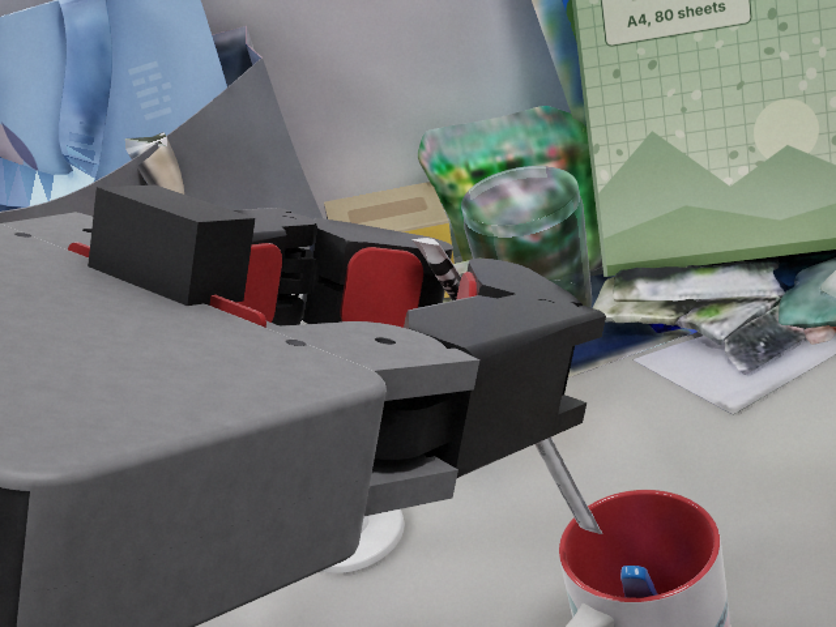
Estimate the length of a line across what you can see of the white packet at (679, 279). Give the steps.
Actual span ≈ 12.0 cm
Opposite edges: (614, 282), (774, 277)
Span in the image = √((774 - 614)² + (282 - 277)²) = 160 px
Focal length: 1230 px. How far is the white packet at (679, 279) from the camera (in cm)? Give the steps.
Distance from the camera = focal length · actual span / span in the image = 1230 · 12.0 / 160 = 92.2 cm
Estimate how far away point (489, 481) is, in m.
0.837
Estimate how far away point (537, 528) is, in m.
0.788
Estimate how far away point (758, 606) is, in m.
0.695
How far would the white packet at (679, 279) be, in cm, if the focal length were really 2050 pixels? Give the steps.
Distance from the camera = focal length · actual span / span in the image = 2050 · 12.0 / 160 = 153.8 cm
